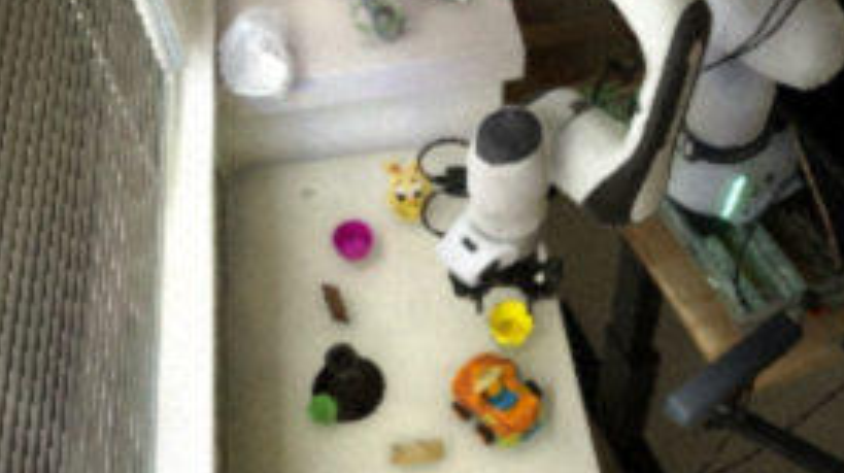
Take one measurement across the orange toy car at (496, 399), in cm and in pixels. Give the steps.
Actual size: about 11.7 cm
Opposite edges: (463, 366), (531, 434)
Size in pixels = sqrt((531 - 463)^2 + (434 - 366)^2) = 96 px
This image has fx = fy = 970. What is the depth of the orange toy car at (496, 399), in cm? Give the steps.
Distance = focal length * actual size / size in pixels = 970 * 11.7 / 96 = 118.2 cm
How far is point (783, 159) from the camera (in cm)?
140.9
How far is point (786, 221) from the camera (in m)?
1.44
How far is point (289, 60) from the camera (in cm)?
129.2
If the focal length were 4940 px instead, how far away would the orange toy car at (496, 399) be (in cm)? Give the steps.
Distance = focal length * actual size / size in pixels = 4940 * 11.7 / 96 = 602.1 cm
